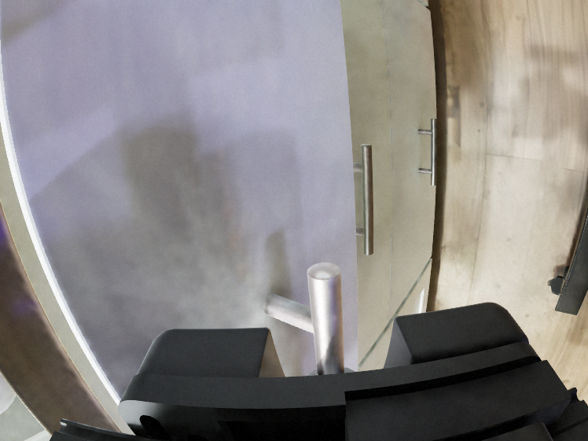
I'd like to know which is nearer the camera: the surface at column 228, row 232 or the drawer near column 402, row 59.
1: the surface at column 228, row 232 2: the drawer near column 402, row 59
1

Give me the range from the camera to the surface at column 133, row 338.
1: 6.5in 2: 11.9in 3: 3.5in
3

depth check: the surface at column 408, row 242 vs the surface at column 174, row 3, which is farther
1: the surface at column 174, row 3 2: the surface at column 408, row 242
2

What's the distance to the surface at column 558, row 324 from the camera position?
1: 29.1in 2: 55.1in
1

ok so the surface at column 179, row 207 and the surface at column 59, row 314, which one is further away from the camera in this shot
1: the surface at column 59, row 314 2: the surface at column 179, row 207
1

